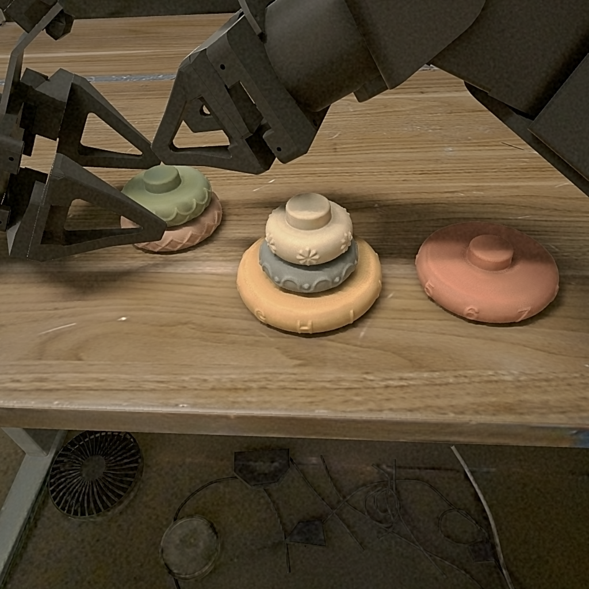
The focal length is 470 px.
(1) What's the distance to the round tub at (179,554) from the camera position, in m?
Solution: 0.936
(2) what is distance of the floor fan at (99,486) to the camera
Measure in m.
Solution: 1.056
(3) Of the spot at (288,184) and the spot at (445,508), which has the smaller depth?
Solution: spot at (288,184)
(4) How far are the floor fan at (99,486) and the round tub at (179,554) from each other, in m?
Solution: 0.256
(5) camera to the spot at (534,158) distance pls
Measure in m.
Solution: 0.408
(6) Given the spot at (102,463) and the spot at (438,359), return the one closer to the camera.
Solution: spot at (438,359)
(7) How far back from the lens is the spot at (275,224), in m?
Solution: 0.272
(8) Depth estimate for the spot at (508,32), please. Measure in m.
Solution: 0.192
